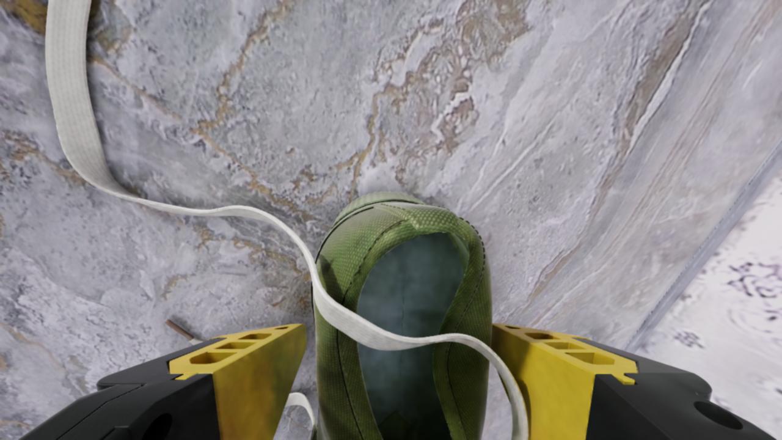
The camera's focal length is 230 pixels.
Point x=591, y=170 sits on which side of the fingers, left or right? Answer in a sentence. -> The lateral correction needed for point x=591, y=170 is to the right.
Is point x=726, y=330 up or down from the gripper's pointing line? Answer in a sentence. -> In the end effector's frame, the vertical direction toward point x=726, y=330 is down.
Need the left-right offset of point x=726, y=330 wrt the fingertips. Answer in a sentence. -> Measured left/right from the fingertips, point x=726, y=330 sits 23.5cm right.
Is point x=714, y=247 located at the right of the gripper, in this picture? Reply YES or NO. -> YES
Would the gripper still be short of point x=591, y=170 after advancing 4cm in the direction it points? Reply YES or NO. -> NO
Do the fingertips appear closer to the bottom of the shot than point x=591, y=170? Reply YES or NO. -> YES.
